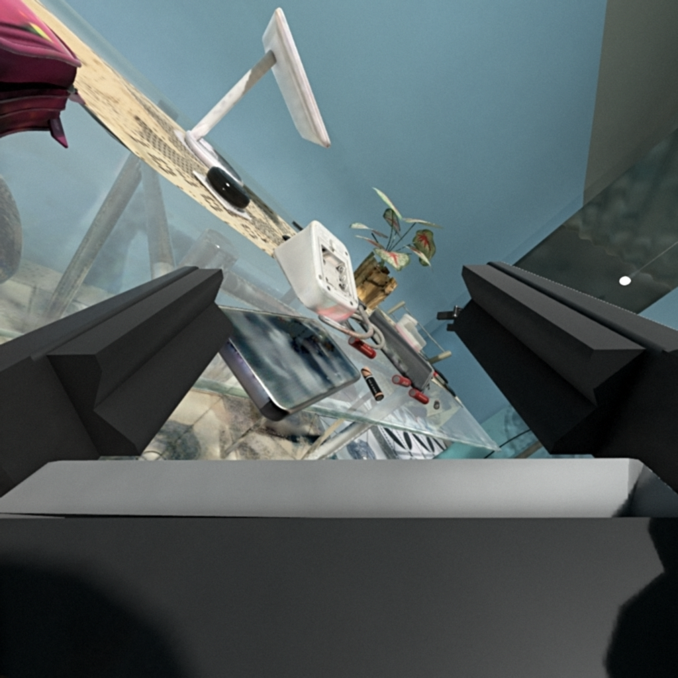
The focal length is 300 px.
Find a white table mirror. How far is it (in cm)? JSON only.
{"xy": [300, 108], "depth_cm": 50.1}
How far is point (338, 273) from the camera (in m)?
0.428
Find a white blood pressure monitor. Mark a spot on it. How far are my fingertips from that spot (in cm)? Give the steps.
Where the fingertips would meet: pixel (342, 287), depth ~ 10.8 cm
White blood pressure monitor: pixel (330, 290), depth ~ 36.4 cm
Ahead = object depth - fingertip depth = 36.4 - 10.8 = 25.6 cm
Right of the fingertips ~ -1.1 cm
Down from the fingertips ~ -4.1 cm
Distance = sqrt(ahead**2 + right**2 + down**2) = sqrt(25.6**2 + (-1.1)**2 + (-4.1)**2) = 25.9 cm
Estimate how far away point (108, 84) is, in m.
0.357
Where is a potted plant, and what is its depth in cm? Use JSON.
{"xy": [369, 289], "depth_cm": 80.3}
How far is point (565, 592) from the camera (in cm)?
1.7
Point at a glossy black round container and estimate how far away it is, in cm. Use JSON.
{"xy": [226, 188], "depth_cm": 39.4}
